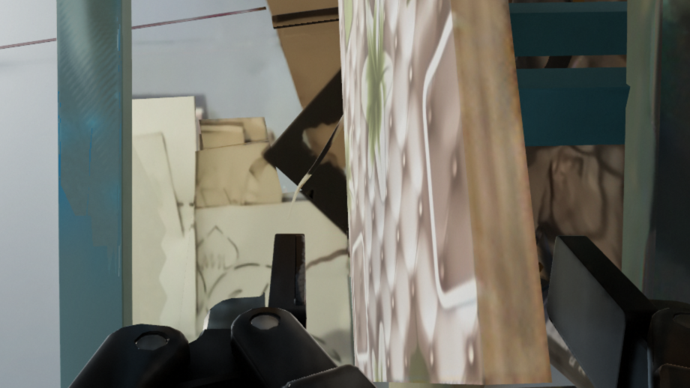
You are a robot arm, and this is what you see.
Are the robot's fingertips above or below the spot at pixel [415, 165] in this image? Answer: below
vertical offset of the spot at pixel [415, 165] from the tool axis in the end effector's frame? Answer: 0.012 m down
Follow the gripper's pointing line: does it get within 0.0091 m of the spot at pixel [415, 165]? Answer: no
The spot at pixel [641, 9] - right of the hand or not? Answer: yes
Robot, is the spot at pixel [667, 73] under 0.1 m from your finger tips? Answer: no
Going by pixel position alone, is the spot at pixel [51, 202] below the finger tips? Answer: no
